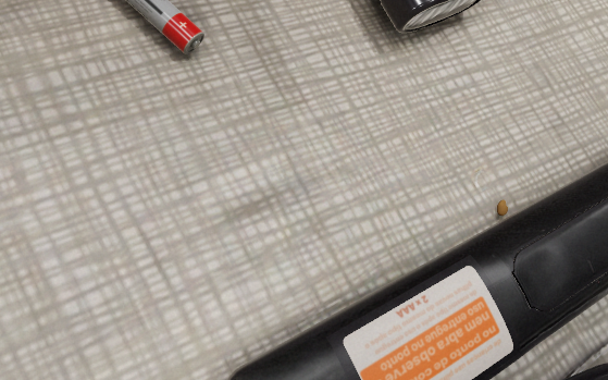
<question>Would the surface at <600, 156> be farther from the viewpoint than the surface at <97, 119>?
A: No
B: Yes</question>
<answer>B</answer>
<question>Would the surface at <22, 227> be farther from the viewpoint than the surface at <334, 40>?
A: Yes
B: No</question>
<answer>B</answer>
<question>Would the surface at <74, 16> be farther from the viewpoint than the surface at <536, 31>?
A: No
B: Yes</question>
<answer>A</answer>
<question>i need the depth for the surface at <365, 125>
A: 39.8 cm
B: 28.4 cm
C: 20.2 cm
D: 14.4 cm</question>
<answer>C</answer>
